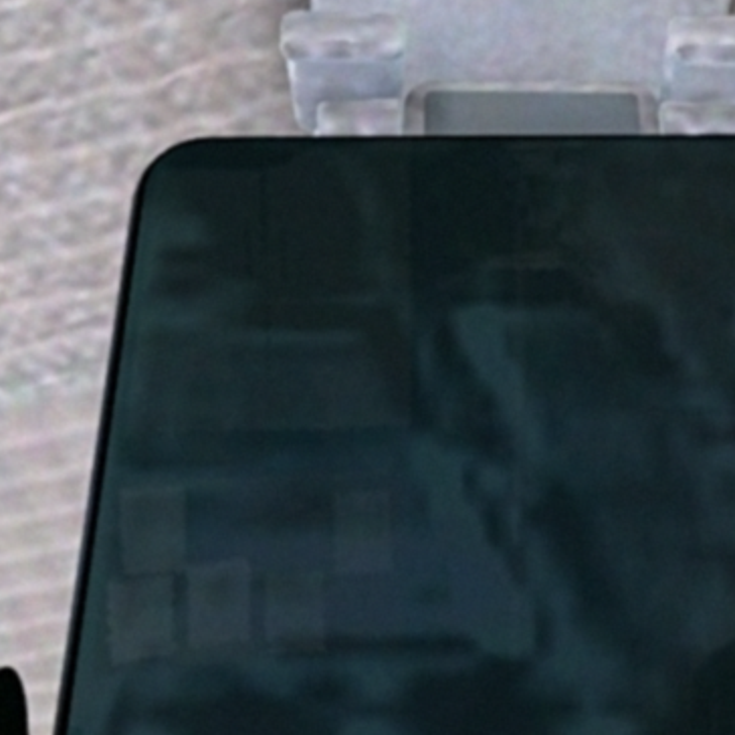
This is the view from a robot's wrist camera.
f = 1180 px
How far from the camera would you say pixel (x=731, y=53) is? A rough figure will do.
14 centimeters
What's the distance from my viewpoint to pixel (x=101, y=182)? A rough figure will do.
22 centimeters
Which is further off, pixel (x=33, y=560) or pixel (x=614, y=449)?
pixel (x=33, y=560)
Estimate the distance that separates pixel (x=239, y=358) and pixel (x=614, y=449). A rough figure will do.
4 centimeters
